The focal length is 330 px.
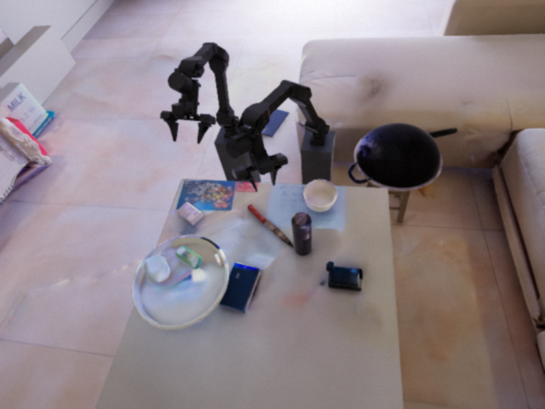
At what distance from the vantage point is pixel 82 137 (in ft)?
7.864

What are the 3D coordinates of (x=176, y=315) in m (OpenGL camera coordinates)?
(-0.296, -0.343, -1.018)

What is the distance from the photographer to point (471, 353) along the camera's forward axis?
1.347 metres

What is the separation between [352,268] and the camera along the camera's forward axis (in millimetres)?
1061

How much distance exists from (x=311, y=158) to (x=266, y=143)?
0.700 metres

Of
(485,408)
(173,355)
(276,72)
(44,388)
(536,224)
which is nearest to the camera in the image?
(173,355)

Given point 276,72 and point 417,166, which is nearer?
point 417,166

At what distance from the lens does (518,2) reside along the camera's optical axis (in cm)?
180.9

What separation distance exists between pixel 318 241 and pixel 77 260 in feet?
4.554

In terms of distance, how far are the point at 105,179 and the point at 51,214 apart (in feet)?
1.203

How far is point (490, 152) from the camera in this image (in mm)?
1656

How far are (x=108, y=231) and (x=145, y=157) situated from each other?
57.6 centimetres

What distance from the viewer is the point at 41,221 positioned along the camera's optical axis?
1.986 meters

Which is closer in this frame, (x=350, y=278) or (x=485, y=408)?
(x=350, y=278)

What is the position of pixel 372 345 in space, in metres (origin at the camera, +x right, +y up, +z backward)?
(0.294, -0.414, -0.969)

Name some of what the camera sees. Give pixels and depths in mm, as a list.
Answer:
- black wok (414,166): 1331 mm
- dark rectangular box (240,272): 1107 mm
- white round container (322,194): 1282 mm
- blue flower-patterned rectangle (200,191): 1374 mm
- green rounded block (189,256): 1081 mm

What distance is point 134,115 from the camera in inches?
97.71

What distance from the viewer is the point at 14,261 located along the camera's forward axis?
1840 mm
